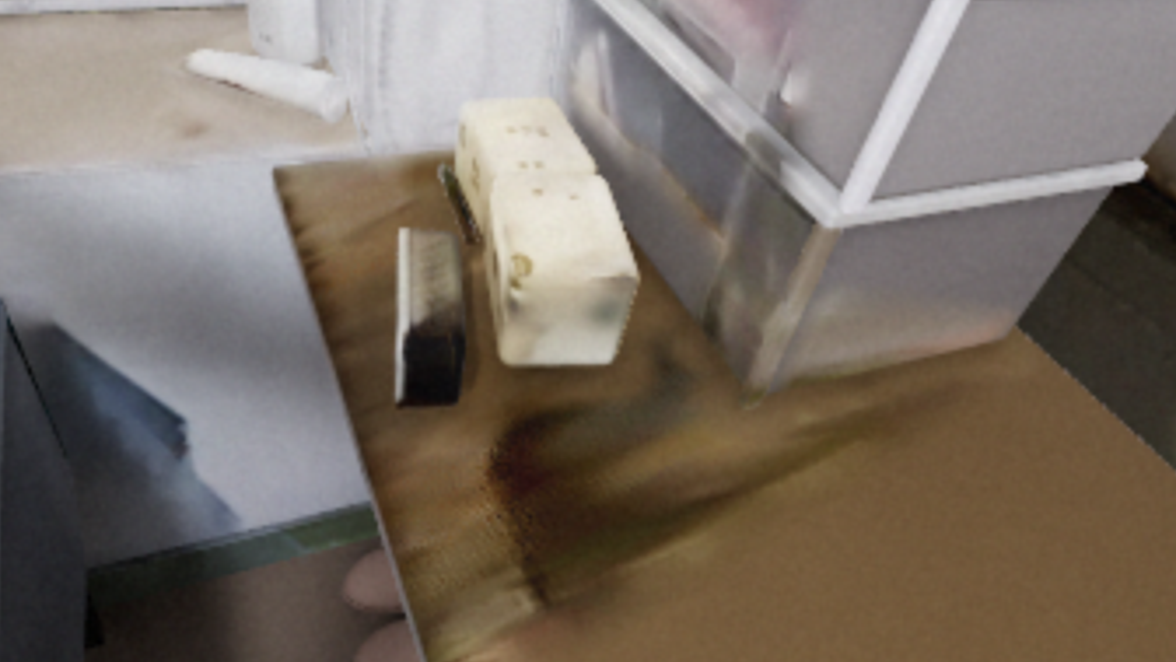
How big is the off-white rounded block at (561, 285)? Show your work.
Actual size ≈ 15.0 cm
Endpoints: (557, 175), (565, 363)
Apparent size = √((565 − 557)² + (363 − 175)²) = 188 px
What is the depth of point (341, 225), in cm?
75.7
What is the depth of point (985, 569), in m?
0.576
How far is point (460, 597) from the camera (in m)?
0.512
